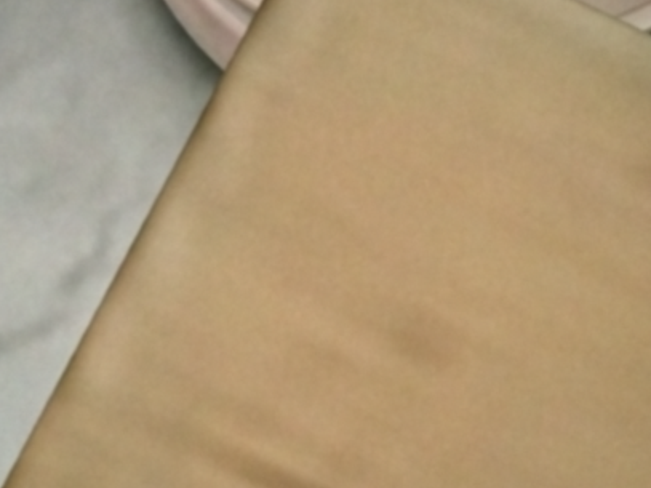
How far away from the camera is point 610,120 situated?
1.054ft

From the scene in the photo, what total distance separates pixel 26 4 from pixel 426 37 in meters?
0.174

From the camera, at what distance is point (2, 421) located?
0.471 metres

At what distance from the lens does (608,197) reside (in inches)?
12.58

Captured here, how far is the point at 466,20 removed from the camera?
325 mm

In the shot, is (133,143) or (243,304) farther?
(133,143)

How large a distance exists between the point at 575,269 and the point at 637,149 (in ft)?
0.047

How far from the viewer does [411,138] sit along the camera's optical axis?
0.322 metres

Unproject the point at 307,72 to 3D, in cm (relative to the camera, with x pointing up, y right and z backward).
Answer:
(1.8, -0.2, -32.5)

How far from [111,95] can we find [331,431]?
176 mm

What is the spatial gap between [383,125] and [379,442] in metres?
0.034

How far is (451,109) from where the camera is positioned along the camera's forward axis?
0.323 metres

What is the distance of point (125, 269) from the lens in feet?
1.056

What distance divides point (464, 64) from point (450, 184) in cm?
1.3

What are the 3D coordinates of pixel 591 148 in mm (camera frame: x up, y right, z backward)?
(10, 28, -321)

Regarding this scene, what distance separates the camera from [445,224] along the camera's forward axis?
0.320 metres

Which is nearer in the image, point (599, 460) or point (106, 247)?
point (599, 460)

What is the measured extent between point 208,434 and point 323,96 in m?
0.038

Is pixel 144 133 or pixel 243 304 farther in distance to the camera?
pixel 144 133

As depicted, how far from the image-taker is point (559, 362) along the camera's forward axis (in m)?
0.316

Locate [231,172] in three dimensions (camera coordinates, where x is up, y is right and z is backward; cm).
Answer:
(0.8, -1.0, -32.3)
